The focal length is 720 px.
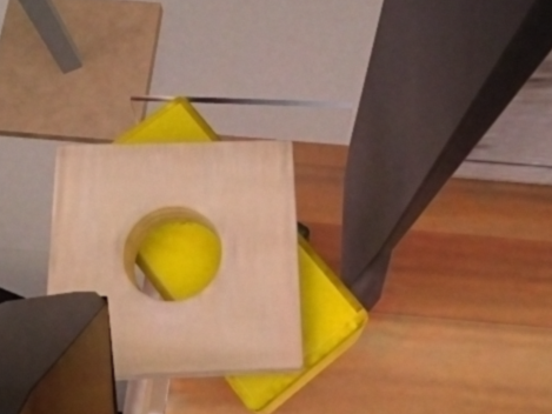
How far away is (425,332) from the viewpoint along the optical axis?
21.6 cm

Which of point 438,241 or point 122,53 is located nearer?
point 438,241

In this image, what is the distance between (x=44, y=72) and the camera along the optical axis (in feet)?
2.74

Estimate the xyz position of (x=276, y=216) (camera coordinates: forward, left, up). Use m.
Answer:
(0.129, 0.000, -0.002)

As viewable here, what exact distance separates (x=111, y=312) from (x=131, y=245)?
1.4 centimetres

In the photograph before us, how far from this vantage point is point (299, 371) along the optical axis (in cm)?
12.7

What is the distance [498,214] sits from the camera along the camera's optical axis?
22.7cm

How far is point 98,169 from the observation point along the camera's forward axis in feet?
0.43

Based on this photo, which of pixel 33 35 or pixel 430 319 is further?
pixel 33 35

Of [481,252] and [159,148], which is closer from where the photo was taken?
[159,148]

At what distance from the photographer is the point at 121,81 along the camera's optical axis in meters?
0.83

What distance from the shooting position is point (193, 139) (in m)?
0.14

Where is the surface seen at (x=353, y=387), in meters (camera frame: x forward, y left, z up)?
(0.211, -0.023, -0.053)

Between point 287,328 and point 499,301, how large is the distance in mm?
116

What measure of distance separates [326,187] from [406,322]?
0.162 ft

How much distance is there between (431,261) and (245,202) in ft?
0.36

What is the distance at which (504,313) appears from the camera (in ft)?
0.71

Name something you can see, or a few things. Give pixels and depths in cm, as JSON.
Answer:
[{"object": "natural wood square block", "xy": [254, 199], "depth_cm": 13.0}]
